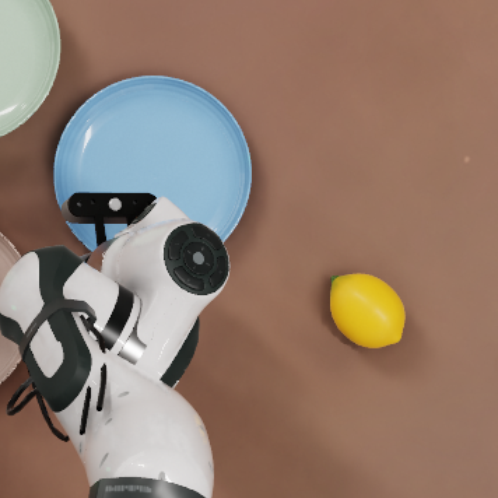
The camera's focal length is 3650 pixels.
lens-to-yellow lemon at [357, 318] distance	3.6m
